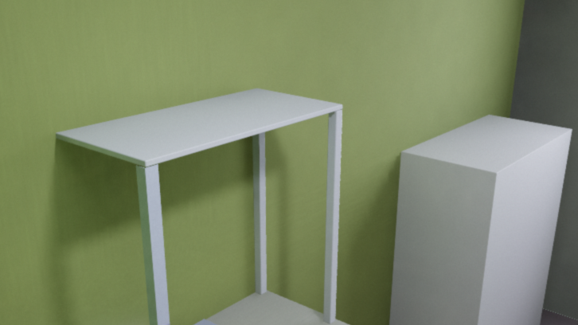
What's farther from the viewpoint: the surface at column 193, row 49 or the surface at column 298, row 23?
[a] the surface at column 193, row 49 [b] the surface at column 298, row 23
b
What distance separates the surface at column 201, row 272 from the surface at column 298, row 23?
[a] 0.86 m [b] 1.27 m
a
Could you estimate how far the surface at column 289, row 127 is from the camera?
[a] 1.39 m [b] 2.30 m
b
please estimate depth for the surface at column 201, row 272
[a] 2.10 m [b] 3.19 m
a
